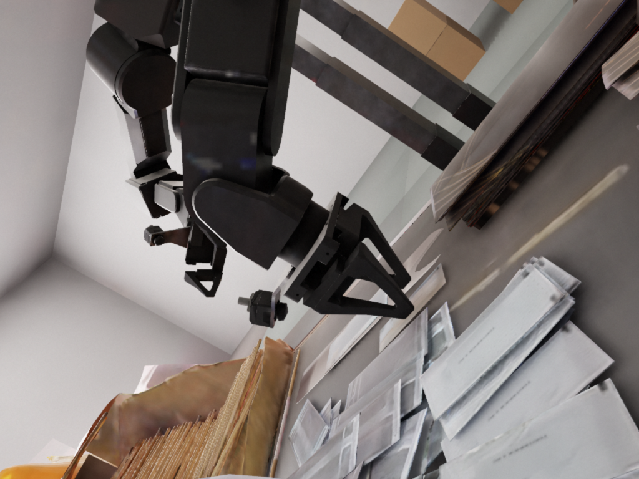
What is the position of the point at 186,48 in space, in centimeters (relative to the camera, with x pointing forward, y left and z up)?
(30.0, 9.4, 13.5)

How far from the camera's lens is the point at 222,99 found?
0.303 meters

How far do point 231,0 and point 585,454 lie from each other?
1.062 feet

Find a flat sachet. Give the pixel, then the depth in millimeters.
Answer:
(438, 275), 364 millimeters

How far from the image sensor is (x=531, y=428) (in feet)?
0.597

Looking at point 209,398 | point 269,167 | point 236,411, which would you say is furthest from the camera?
point 209,398

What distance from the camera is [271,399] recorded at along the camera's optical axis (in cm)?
58.0

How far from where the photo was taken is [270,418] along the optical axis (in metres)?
0.557

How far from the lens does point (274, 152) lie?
1.084 feet

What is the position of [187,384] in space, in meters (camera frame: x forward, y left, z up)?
(0.778, 0.242, -0.267)

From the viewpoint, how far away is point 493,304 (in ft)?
0.771

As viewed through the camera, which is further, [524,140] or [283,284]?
[283,284]

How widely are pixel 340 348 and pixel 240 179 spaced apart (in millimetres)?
251

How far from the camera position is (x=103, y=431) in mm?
818

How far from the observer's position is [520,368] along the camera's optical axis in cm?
20.9

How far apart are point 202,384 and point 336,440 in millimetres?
507

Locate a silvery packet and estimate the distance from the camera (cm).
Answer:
[341,448], 31.7 cm

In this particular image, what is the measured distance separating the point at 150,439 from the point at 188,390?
11.4cm

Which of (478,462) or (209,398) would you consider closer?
(478,462)
